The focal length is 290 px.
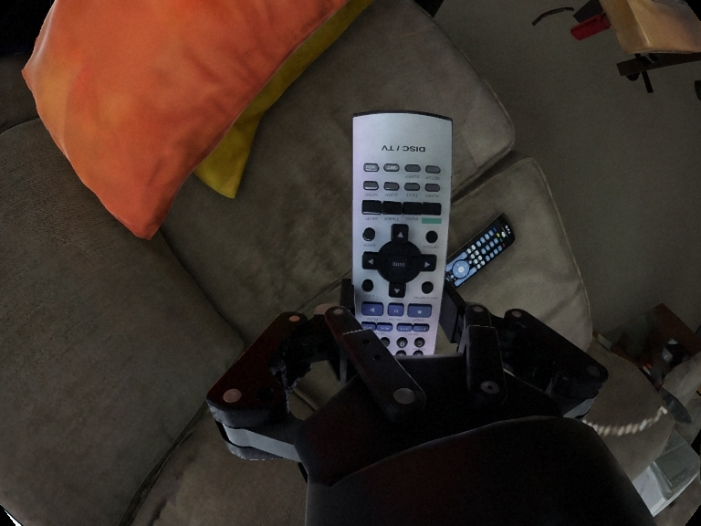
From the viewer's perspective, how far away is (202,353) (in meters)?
0.35

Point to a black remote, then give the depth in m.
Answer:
(465,269), 0.403 m

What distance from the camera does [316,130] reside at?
374 mm

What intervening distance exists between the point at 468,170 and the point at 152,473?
0.61 metres

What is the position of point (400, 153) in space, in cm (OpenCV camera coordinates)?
(2.4, -5.3, 13.4)

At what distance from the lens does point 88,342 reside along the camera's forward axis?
0.22 metres

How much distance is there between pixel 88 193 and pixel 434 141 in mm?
431

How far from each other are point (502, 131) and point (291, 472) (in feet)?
1.96

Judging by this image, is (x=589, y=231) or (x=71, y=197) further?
(x=589, y=231)

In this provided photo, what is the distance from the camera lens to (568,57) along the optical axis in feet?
2.30

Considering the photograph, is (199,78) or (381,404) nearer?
(381,404)

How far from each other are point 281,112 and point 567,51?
1.15 m

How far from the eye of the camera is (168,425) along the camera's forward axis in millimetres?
279

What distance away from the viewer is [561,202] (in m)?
0.88

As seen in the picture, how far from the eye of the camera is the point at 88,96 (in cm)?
16.8

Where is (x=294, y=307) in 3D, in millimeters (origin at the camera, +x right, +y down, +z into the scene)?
(-91, 72, 465)

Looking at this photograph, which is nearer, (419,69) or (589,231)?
(419,69)

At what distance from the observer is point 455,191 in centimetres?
41.1
